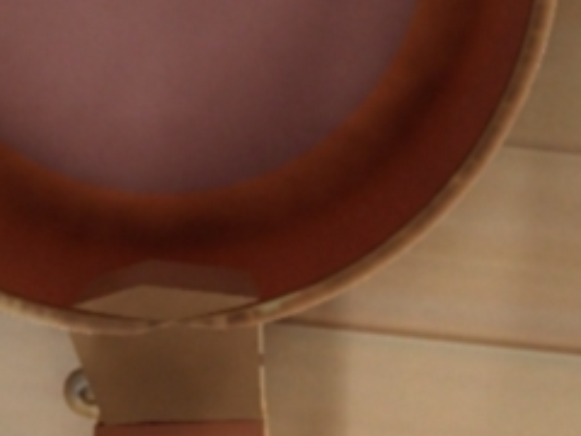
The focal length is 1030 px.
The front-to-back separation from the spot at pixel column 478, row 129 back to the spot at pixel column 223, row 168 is 2.5 cm.
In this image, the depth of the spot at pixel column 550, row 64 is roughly 13.6 cm.
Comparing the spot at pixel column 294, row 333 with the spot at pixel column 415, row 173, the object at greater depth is the spot at pixel column 294, row 333.
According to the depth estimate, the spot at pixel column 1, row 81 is 13.5 cm from the camera.
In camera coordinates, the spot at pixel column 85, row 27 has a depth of 13.3 cm.
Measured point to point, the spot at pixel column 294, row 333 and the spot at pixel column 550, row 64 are 5.1 cm apart.
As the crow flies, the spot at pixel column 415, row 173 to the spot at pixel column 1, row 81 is 5.5 cm.
